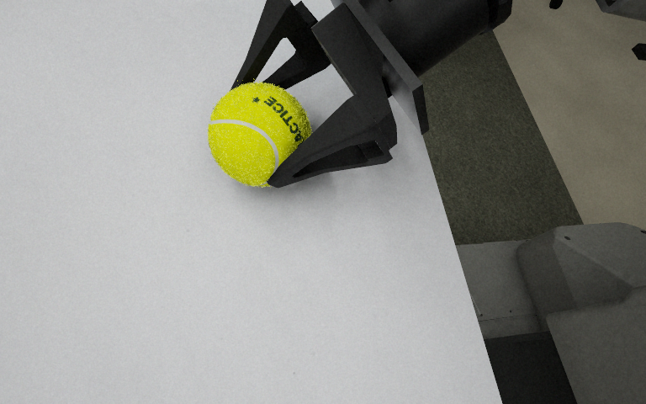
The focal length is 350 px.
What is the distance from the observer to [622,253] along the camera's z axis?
613 mm

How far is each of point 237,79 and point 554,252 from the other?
0.673 meters

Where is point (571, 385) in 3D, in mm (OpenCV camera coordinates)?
(315, 233, 438)

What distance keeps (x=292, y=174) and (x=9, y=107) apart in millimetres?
208

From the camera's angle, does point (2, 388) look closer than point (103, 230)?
Yes

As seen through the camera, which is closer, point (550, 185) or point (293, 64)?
point (293, 64)

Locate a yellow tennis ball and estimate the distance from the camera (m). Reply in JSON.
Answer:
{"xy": [251, 151], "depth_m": 0.198}

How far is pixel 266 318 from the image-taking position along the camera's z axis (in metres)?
0.210

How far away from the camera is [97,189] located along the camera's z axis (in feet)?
0.744

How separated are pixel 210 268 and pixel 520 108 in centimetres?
144.2

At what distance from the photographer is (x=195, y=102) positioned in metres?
0.269

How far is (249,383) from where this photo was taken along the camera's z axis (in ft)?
0.635

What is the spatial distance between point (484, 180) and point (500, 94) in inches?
16.75

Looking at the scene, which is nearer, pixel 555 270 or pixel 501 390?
pixel 501 390

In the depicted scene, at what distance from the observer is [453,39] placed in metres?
0.189

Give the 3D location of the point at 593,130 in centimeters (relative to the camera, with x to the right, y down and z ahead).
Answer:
(105.6, -28.1, 134.8)

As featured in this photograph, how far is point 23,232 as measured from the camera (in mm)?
208

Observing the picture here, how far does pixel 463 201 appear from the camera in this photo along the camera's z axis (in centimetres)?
109.5
